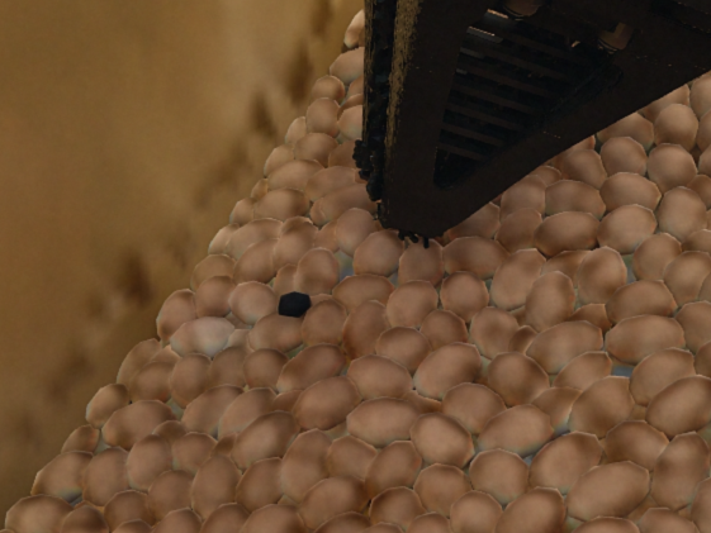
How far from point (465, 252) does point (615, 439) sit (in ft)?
0.225

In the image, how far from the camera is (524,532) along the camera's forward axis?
26.7 centimetres

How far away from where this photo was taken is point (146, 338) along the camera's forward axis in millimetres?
353

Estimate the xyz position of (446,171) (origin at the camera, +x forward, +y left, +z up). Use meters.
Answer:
(0.298, -0.020, 0.021)

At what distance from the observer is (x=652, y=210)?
318 millimetres

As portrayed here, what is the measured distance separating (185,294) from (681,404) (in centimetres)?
14.0

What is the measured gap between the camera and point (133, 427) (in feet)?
1.069

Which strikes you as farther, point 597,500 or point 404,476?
point 404,476

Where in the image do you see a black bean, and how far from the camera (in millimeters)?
(293,308), 330 millimeters

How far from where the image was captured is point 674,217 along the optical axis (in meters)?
0.311

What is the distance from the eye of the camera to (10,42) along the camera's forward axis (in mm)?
295

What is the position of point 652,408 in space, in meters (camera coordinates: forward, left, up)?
(0.277, -0.060, -0.029)

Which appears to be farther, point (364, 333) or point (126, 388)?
point (126, 388)

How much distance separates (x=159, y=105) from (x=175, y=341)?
2.33 inches

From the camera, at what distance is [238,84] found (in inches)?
14.66

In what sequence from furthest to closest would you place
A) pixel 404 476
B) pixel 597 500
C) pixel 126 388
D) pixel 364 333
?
pixel 126 388, pixel 364 333, pixel 404 476, pixel 597 500

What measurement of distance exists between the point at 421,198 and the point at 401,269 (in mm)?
36

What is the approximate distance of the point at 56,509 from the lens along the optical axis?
311mm
